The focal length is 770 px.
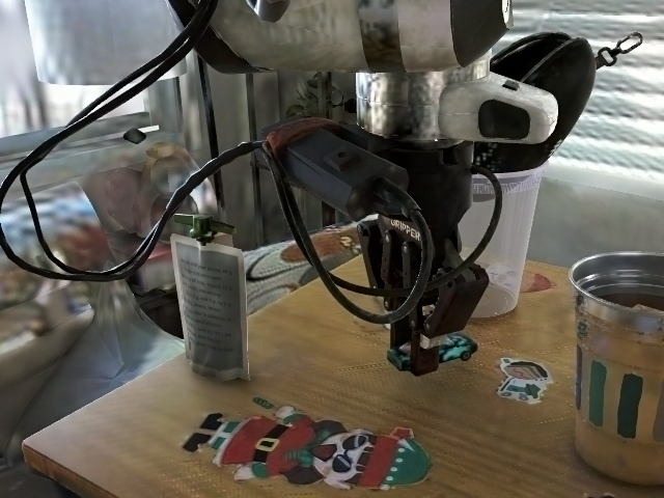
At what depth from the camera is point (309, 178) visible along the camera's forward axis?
1.512 feet

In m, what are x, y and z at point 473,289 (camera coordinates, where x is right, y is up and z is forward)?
(0.093, -0.027, 0.507)

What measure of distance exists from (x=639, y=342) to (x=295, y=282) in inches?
50.08

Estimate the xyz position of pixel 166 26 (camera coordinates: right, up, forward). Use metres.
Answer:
(-0.364, 0.489, 1.697)

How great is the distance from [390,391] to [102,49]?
128.5 centimetres

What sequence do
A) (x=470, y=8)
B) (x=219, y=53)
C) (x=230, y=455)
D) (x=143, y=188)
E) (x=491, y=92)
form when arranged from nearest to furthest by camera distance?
1. (x=470, y=8)
2. (x=219, y=53)
3. (x=491, y=92)
4. (x=230, y=455)
5. (x=143, y=188)

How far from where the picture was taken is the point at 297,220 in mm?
465

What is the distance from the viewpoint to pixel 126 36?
163.4cm

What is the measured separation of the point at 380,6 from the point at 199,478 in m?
0.308

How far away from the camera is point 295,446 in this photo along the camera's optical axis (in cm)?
52.1

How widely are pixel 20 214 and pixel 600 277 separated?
137.4cm

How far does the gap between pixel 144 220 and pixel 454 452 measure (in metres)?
1.606

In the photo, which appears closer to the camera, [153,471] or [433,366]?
[153,471]

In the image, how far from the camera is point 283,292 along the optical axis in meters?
1.664

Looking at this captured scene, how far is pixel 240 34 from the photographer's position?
39.8 centimetres

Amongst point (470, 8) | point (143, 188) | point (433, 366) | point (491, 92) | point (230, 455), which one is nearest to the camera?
point (470, 8)

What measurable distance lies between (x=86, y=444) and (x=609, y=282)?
0.368 metres

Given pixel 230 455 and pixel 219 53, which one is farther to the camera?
pixel 230 455

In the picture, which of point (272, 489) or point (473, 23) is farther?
point (272, 489)

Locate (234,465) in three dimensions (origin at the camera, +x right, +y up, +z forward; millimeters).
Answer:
(-63, -141, 504)

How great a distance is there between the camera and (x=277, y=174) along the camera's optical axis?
48.1 centimetres

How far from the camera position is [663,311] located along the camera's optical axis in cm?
49.3

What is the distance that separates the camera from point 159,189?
6.329 feet
